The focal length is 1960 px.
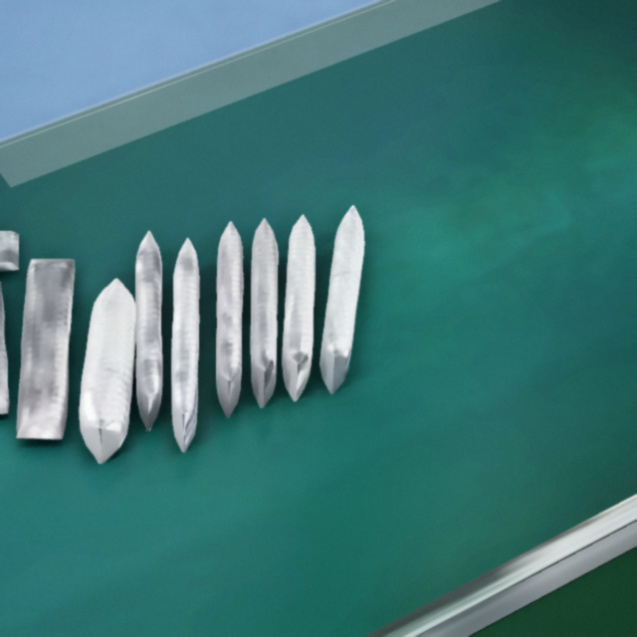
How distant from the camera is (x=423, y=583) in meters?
0.791

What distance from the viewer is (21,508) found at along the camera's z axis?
80.3 cm

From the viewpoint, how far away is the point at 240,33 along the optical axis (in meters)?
2.146

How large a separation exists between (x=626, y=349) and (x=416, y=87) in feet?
0.626

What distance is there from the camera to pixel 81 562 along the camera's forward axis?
78.7 cm

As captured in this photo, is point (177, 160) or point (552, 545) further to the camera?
point (177, 160)

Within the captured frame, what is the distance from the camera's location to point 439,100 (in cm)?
98.1

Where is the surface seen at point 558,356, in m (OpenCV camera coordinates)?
(0.107, 0.017, 0.874)

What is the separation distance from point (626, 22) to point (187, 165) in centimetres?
25.6

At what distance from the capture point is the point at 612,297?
0.900m

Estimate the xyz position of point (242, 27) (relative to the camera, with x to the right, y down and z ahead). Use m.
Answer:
(-0.084, -0.320, 2.153)

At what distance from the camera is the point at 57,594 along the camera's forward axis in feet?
2.548

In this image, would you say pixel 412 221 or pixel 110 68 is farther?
pixel 110 68

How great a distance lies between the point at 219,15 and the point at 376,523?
1.424 metres

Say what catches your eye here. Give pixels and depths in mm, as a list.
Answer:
- silver packet (187, 381): 818 mm

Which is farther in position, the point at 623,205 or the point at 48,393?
the point at 623,205

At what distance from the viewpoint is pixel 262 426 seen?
83.8 cm

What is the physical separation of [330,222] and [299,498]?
16.1 centimetres
